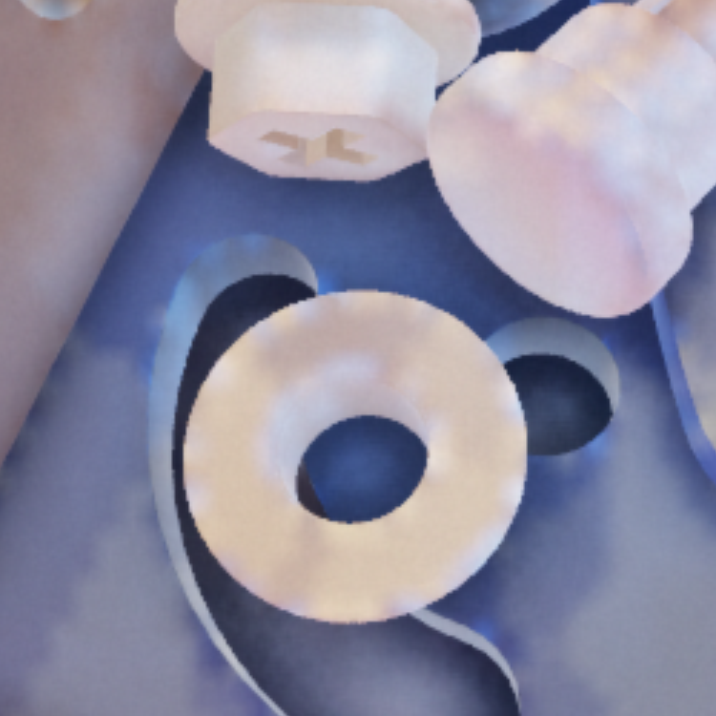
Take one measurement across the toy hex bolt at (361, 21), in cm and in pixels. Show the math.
Physical size ~ 3.1 cm
Opposite edges: (174, 21), (477, 21)
Size in the image = 477 - 174 = 303 px
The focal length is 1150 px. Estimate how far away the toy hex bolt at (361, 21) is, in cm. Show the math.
Distance from the camera = focal length * physical size / size in the image = 1150 * 3.1 / 303 = 11.8 cm
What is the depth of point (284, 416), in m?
0.112
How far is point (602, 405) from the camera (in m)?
0.136
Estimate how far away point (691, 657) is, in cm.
10.8
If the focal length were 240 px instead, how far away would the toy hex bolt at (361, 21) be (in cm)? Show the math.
Distance from the camera = focal length * physical size / size in the image = 240 * 3.1 / 303 = 2.5 cm
